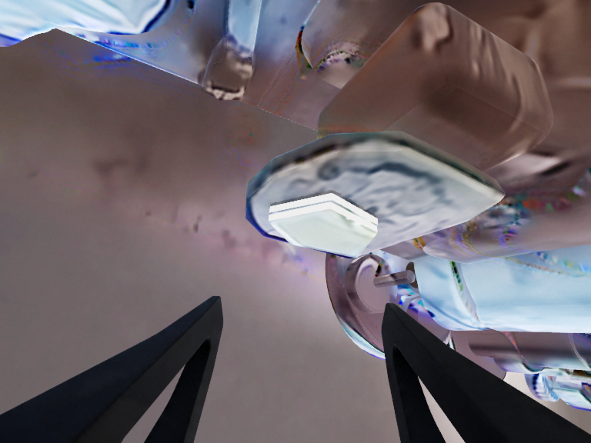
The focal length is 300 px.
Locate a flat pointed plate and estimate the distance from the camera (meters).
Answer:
(425,187), 0.103 meters

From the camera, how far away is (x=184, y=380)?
0.095 metres

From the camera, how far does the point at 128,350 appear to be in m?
0.071

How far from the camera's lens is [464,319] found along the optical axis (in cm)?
19.4

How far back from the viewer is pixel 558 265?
134 millimetres

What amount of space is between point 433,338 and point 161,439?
81mm

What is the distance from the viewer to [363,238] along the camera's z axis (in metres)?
0.133

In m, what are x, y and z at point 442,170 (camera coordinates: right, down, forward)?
(0.046, -0.016, 0.094)

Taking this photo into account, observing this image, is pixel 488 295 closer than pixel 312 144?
No

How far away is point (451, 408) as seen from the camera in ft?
0.209

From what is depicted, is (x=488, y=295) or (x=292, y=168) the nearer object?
(x=292, y=168)

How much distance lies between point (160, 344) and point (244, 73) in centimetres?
21.8

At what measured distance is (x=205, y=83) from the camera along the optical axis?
24.1cm

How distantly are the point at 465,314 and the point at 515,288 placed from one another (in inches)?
1.93

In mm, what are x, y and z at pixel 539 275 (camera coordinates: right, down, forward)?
(114, 25, 140)

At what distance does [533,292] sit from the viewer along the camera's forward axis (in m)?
0.144

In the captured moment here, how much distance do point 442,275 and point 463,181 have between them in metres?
0.107
